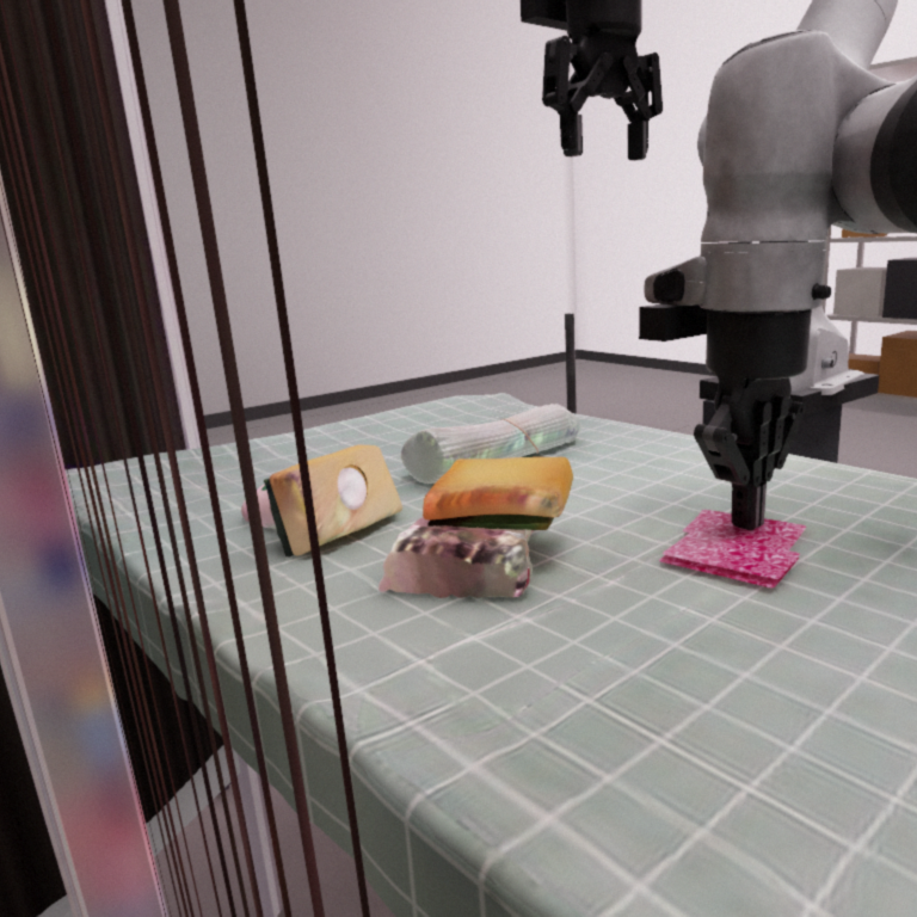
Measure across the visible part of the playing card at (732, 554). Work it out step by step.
Actual span ~ 8.6 cm
Edge pixels: (674, 543), (789, 566)
Apparent span = sqrt((789 - 674)**2 + (566 - 543)**2) = 117 px
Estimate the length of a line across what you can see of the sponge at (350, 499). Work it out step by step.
Actual span ~ 6.4 cm
Edge pixels: (332, 453), (362, 528)
Apparent span = sqrt((362 - 332)**2 + (528 - 453)**2) = 81 px
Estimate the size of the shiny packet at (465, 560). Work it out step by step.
Actual span ~ 9.7 cm
Edge pixels: (389, 553), (532, 567)
Apparent span = sqrt((532 - 389)**2 + (567 - 553)**2) = 144 px
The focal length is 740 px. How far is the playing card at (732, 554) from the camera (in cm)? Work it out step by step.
Distance = focal length * actual span / apparent span = 740 * 8.6 / 117 = 54.4 cm
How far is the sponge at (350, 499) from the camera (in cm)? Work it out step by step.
Distance = focal length * actual span / apparent span = 740 * 6.4 / 81 = 58.5 cm
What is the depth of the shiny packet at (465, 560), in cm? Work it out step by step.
Distance = focal length * actual span / apparent span = 740 * 9.7 / 144 = 49.8 cm
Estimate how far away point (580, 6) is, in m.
0.71
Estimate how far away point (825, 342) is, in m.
1.01
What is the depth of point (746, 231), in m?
0.50
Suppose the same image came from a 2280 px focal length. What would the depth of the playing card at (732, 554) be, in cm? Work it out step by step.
Distance = focal length * actual span / apparent span = 2280 * 8.6 / 117 = 167.6 cm
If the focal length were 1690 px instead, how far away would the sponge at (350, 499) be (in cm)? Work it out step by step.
Distance = focal length * actual span / apparent span = 1690 * 6.4 / 81 = 133.5 cm
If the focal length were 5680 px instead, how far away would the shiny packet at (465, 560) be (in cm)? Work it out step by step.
Distance = focal length * actual span / apparent span = 5680 * 9.7 / 144 = 382.6 cm
